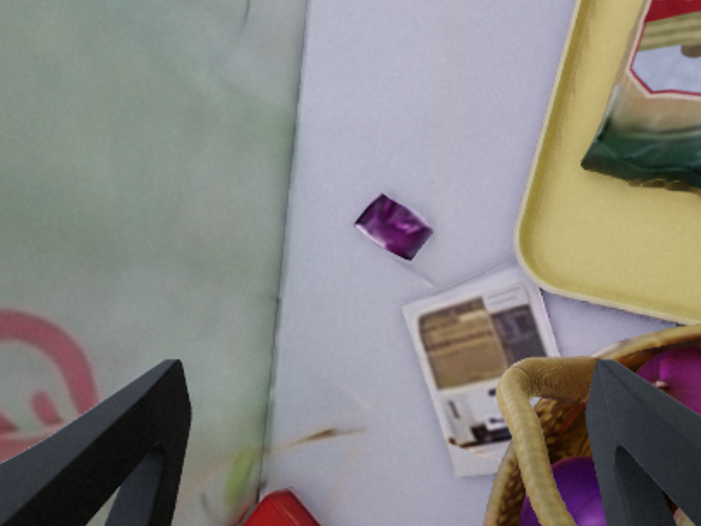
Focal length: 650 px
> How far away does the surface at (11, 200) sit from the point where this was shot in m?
about 0.310 meters
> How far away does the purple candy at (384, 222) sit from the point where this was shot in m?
about 0.505 meters
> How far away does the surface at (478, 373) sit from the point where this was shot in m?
about 0.450 meters
